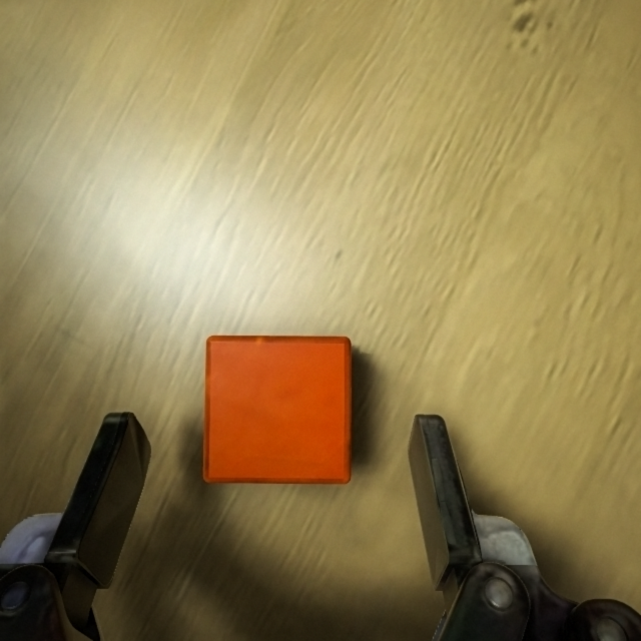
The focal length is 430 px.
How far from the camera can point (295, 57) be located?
16.1 centimetres

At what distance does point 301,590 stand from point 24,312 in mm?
140

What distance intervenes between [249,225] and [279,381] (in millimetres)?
68

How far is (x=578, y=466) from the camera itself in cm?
15.1

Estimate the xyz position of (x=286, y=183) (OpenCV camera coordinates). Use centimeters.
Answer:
(-1.2, -5.0, 15.9)

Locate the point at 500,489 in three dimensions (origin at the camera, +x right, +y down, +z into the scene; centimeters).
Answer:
(6.3, 5.9, 15.1)

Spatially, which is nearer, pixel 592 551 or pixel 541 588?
pixel 541 588

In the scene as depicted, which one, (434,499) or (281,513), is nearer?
(434,499)

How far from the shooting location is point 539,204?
0.514ft

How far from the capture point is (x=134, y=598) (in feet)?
0.495

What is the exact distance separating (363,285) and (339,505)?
78 millimetres

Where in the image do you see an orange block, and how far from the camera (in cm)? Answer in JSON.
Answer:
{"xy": [300, 417], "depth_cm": 11.4}

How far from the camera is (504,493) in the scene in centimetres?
15.1

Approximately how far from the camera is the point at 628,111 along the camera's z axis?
15.8 cm

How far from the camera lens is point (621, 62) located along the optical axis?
0.159 m

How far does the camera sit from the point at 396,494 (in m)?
0.152

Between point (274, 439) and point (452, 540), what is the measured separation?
0.157ft
